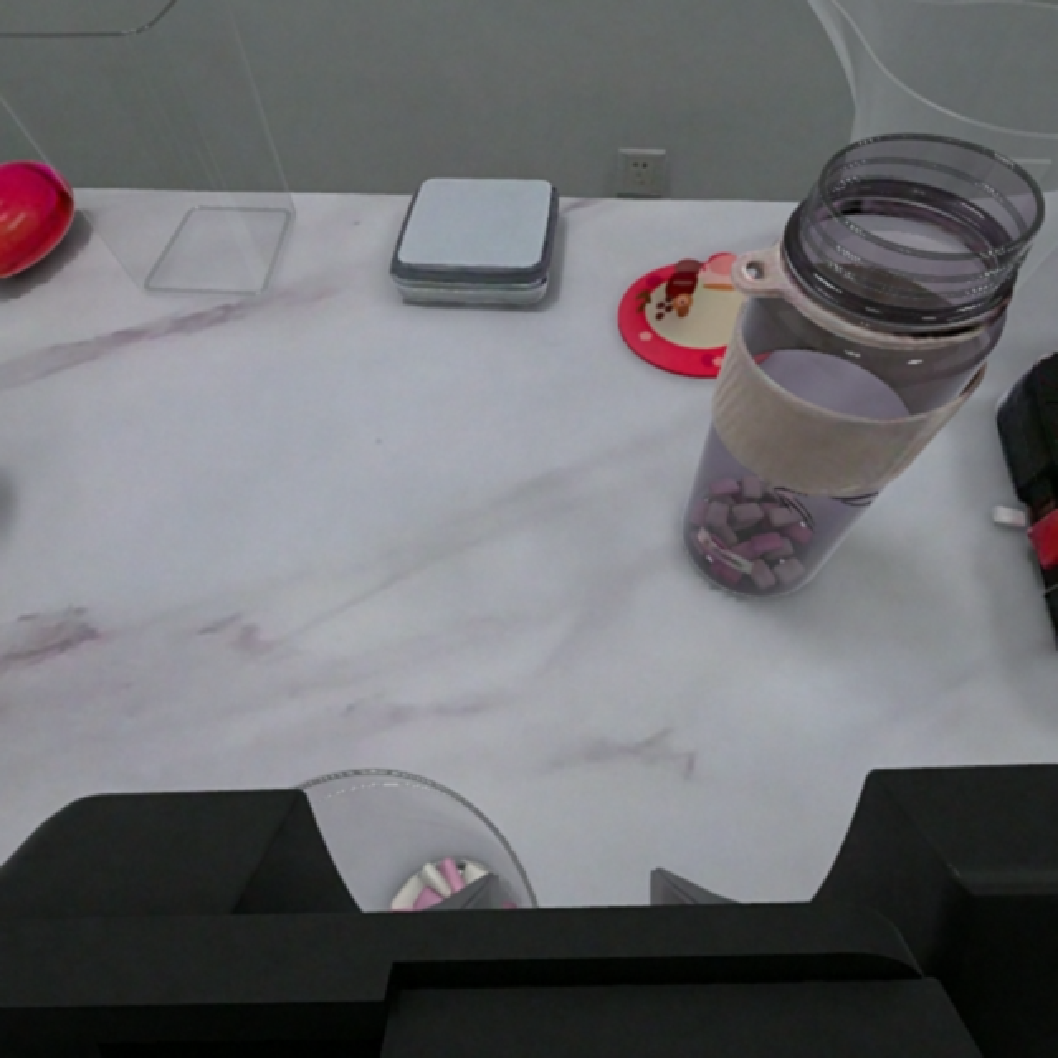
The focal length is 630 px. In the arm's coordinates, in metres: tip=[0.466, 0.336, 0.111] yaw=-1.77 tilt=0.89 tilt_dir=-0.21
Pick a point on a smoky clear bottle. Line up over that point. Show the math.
Smoky clear bottle: pixel (852, 381)
Where the gripper would land: (567, 891)
Offset right in the image ≈ 0.094 m
Offset up in the image ≈ 0.133 m
Image right, in the arm's axes = (cos(yaw), sin(yaw)) = (cos(-1.77), sin(-1.77)) = (-0.198, -0.980)
Image up, in the arm's axes = (-sin(yaw), cos(yaw)) = (0.980, -0.198)
Move = offset right * image right + offset up * image up = 0.094 * (-0.198, -0.980) + 0.133 * (0.980, -0.198) = (0.112, -0.118) m
New position = tip + move = (0.466, 0.336) + (0.112, -0.118) = (0.578, 0.218) m
Length of the move = sqrt(0.112^2 + (-0.118)^2) = 0.163 m
Lined up before the move (within 0.02 m)? 0.163 >= 0.02, so no
